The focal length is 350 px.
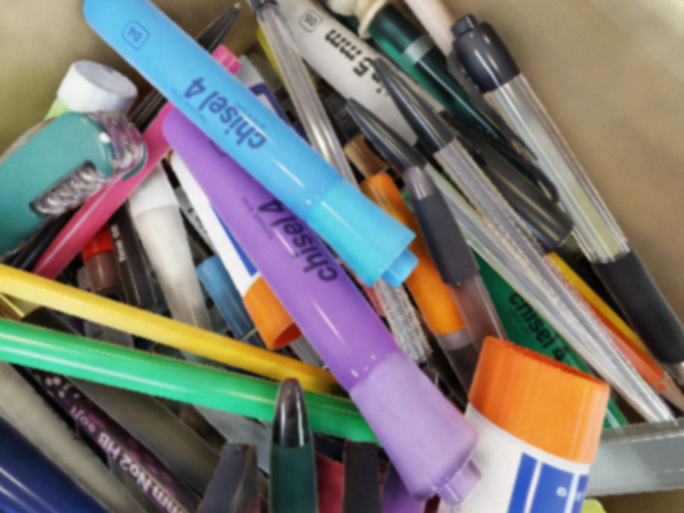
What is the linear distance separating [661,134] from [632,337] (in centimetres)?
6.9

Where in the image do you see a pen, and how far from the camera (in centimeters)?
[500, 66], 8.4 centimeters

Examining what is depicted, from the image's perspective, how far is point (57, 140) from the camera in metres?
0.10

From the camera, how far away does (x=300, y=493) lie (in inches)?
3.66

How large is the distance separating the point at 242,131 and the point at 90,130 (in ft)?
0.14

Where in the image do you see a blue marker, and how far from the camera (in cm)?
(258, 133), 8.5 cm

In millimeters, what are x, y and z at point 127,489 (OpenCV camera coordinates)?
(-59, 61, 115)

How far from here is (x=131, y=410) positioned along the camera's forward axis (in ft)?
0.37

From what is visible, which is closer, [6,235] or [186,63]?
[186,63]

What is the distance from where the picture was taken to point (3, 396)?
0.358ft

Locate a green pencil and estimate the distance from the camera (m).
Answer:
[15, 338], 0.097 m

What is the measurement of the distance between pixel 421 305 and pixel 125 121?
0.10 meters

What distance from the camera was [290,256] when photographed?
0.09 m

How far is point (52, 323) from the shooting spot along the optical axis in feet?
0.37

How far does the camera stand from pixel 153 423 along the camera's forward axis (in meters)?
0.11

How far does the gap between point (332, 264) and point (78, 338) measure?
0.07 meters

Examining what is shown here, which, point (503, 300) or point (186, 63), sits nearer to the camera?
point (186, 63)

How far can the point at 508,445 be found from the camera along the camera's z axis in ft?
0.27

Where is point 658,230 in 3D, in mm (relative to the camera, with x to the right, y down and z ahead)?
(89, -9, 99)

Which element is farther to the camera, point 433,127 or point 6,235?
point 6,235
